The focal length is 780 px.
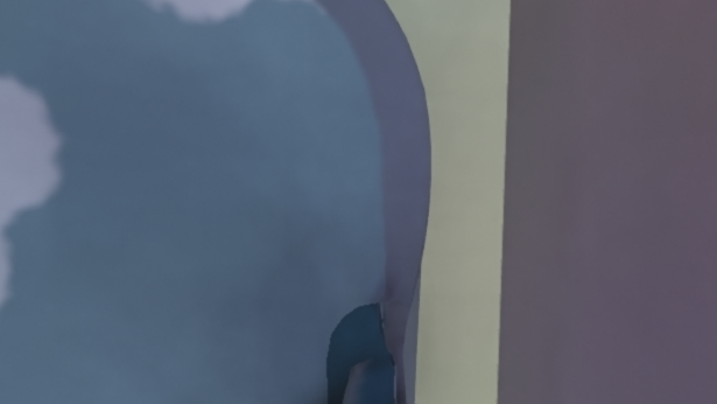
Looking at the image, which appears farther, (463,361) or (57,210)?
(463,361)

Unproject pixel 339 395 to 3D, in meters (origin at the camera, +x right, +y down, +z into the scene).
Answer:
(-0.003, 0.033, 0.131)

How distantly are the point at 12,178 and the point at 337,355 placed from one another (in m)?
0.060

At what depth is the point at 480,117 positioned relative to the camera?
250 mm

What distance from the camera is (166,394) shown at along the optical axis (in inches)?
4.90

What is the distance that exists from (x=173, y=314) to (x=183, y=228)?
1.4cm

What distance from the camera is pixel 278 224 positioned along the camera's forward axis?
5.02 inches

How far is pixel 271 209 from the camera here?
127 mm

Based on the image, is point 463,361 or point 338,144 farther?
point 463,361

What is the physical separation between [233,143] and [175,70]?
0.048 feet

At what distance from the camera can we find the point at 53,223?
12.0 centimetres

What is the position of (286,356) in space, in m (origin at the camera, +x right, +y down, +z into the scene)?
(-0.012, 0.026, 0.129)

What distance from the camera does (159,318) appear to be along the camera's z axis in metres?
0.124

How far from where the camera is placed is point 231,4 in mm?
125

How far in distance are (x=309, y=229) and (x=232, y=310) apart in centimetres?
1.8

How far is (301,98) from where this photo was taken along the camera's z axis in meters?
0.127

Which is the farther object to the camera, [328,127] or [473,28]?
[473,28]

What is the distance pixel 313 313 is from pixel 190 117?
3.8cm

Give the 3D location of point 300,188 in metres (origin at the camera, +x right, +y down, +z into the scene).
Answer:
(-0.010, -0.002, 0.128)

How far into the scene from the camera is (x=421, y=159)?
0.432 ft

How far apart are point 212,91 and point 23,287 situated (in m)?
0.043
